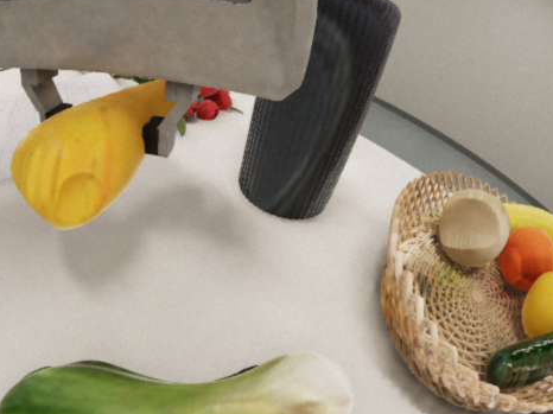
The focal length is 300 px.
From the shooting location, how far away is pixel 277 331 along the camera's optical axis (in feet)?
0.588

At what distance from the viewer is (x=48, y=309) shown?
13.7cm

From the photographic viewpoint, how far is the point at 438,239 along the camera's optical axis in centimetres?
29.8

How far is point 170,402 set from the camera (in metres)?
0.093

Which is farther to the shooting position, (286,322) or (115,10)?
(286,322)

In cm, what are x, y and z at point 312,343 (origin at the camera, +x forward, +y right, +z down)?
(17.9, 2.5, 8.9)

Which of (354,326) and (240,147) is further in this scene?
(240,147)

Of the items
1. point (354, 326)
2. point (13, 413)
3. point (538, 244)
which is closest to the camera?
point (13, 413)

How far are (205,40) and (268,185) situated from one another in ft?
0.502

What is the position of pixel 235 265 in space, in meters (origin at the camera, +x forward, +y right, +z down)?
(0.212, -0.030, 0.043)

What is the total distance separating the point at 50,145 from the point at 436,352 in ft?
0.676

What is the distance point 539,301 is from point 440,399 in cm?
13.5

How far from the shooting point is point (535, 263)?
0.707ft

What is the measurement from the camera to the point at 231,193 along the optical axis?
0.903 feet

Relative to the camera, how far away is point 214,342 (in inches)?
6.38

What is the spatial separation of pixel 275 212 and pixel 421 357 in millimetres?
168

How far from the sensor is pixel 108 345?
0.137 metres
